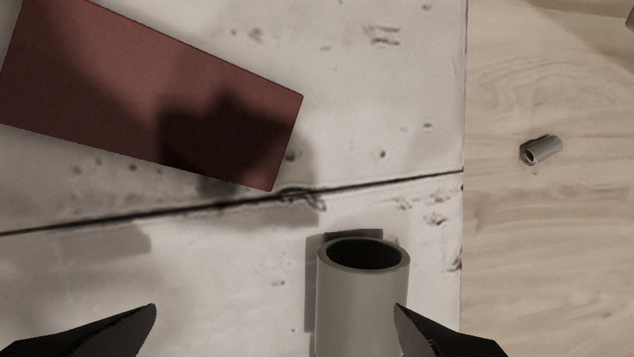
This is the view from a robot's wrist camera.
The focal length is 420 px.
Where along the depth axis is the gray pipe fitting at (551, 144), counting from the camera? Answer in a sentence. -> The camera is 18.3 inches from the gray pipe fitting at (551, 144).
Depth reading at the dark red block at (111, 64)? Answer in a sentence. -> The camera is 4.8 inches from the dark red block at (111, 64).
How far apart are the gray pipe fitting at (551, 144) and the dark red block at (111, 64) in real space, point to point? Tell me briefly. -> Somewhere around 18.5 inches.
